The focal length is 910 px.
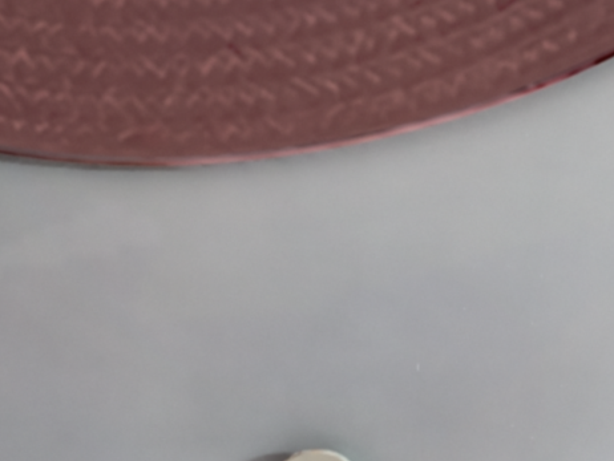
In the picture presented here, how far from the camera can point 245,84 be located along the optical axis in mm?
182

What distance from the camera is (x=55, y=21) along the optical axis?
0.19 meters

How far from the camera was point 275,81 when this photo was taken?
0.18 metres

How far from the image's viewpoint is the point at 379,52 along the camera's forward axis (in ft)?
0.58

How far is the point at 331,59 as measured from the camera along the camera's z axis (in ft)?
0.59
